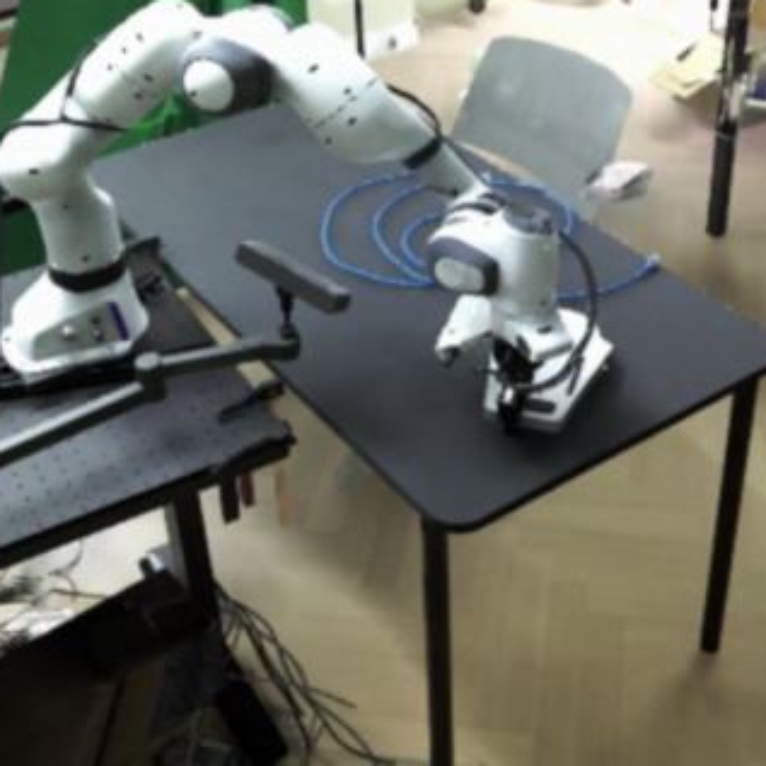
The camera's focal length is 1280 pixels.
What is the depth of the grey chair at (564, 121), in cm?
293.7
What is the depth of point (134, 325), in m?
1.991
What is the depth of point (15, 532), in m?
1.717
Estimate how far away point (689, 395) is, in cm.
196.2
